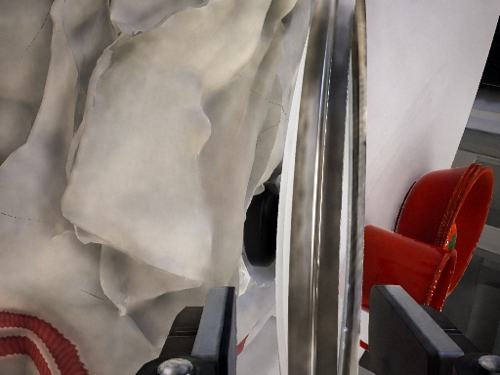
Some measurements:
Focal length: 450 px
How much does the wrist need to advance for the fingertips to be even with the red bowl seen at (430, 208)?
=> roughly 14.3 in
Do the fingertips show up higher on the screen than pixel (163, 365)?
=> yes
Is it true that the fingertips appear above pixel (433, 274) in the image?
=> no
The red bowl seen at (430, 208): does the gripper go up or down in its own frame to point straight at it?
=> down
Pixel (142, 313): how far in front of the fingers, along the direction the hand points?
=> roughly 1.8 in
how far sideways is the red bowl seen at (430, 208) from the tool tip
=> right: 7.0 in
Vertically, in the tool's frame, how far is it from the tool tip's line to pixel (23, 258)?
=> up: 0.6 in
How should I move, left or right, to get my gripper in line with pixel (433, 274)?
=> right
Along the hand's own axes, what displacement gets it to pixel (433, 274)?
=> right: 5.4 in; down: 2.9 in; forward: 9.8 in
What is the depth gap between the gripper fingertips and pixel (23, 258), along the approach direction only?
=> roughly 0.3 in
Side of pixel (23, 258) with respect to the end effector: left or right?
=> left
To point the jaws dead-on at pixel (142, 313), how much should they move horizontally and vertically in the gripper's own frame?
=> left: 2.1 in; down: 0.7 in
